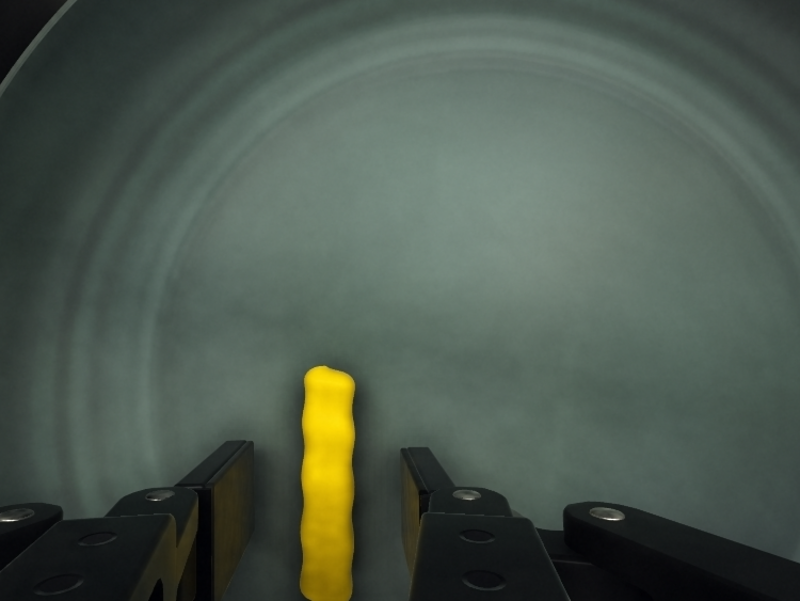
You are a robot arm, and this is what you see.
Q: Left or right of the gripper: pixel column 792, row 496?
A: right
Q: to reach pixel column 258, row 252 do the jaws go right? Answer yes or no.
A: no
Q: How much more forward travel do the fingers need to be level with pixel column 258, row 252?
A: 0.7 cm
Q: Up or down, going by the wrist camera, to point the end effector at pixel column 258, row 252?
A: up
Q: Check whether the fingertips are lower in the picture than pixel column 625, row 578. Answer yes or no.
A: no
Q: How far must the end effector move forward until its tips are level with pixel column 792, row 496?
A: 0.7 cm
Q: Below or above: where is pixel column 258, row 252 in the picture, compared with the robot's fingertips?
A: above
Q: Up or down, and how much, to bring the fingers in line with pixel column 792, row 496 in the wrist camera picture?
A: down: 0.3 cm
